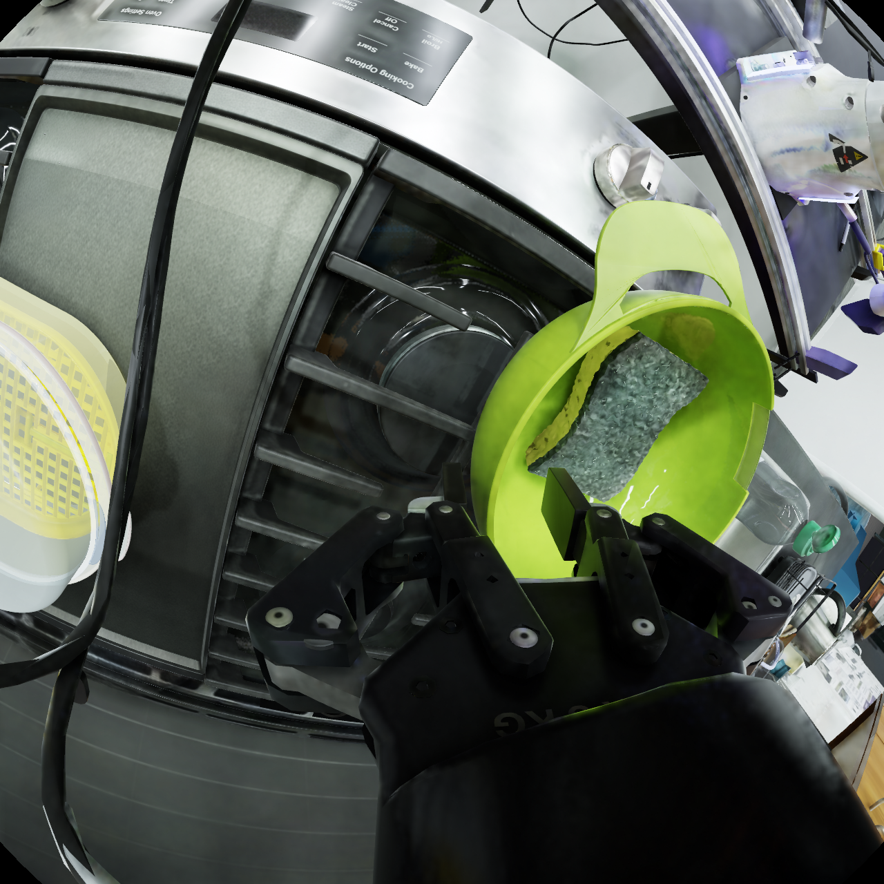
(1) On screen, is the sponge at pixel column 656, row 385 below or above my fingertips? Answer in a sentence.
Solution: The sponge at pixel column 656, row 385 appears above the fingertips in the photo.
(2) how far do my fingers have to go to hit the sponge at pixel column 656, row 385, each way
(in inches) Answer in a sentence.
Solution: It's 3.7 inches right, 1.4 inches up and 1.8 inches forward.
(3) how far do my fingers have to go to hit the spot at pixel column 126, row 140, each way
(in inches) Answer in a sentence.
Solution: It's 7.8 inches left, 7.4 inches up and 1.2 inches forward.
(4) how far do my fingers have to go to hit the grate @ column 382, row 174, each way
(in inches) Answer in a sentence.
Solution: It's 2.1 inches left, 5.7 inches up and 2.5 inches forward.
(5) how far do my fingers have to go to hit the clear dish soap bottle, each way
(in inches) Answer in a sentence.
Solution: It's 9.6 inches right, 2.5 inches down and 2.6 inches forward.
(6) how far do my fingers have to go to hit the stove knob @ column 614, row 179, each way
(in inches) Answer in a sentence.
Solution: It's 3.5 inches right, 6.5 inches up and 3.9 inches forward.
